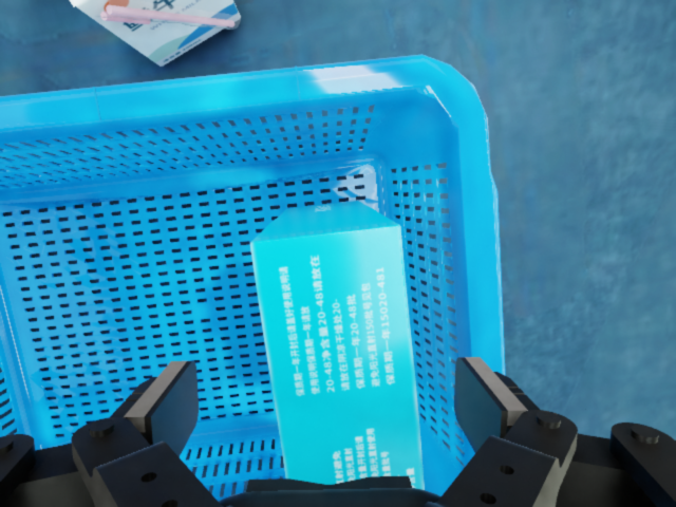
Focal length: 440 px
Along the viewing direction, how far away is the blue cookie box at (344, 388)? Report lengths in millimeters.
156 millimeters.

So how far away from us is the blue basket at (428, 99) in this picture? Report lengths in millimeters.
202 millimeters.

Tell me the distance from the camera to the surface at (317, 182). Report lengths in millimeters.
301 millimeters.

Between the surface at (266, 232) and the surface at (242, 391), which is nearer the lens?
The surface at (266, 232).

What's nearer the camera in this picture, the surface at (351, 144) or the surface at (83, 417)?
The surface at (351, 144).

